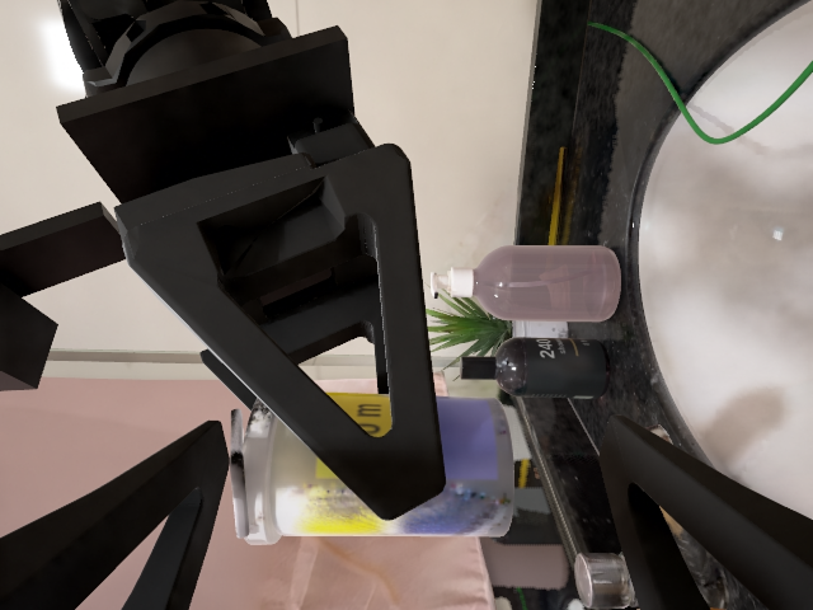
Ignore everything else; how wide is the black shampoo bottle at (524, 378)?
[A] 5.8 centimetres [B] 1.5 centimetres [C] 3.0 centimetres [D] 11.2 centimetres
A
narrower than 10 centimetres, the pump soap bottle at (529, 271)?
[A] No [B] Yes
B
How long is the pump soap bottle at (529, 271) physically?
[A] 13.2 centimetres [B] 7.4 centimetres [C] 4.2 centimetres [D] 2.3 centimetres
A
